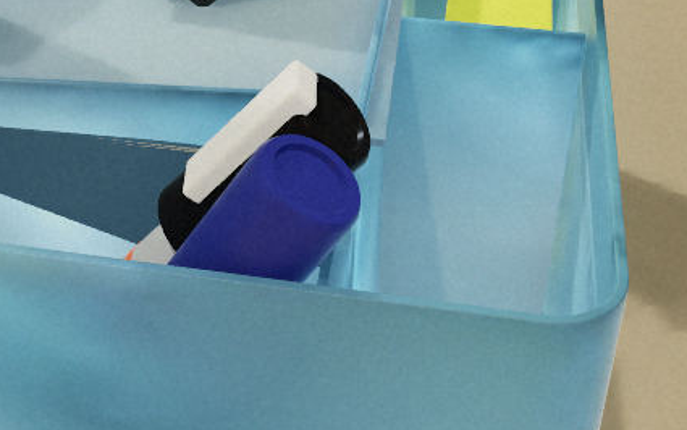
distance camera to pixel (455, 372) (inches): 6.8
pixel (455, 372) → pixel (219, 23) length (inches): 3.9
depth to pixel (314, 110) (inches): 7.1
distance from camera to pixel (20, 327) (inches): 7.1
